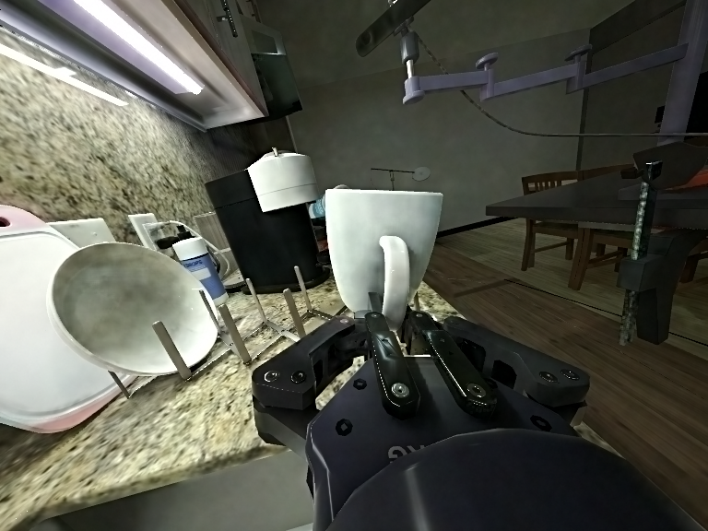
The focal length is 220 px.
| depth to the white mug at (401, 223) | 14.4 centimeters |
| the spot at (585, 362) ↔ the metal dish rack at (242, 354) distance | 161.9 centimeters |
| measured depth of the coffee machine at (241, 205) | 50.1 centimeters |
| distance from camera to the metal dish rack at (242, 354) | 30.3 centimeters |
| the spot at (0, 192) distance from viewpoint | 30.6 centimeters |
| the spot at (59, 280) range from camera | 25.5 centimeters |
| range offset the spot at (288, 90) behind the spot at (642, 495) | 128.5 centimeters |
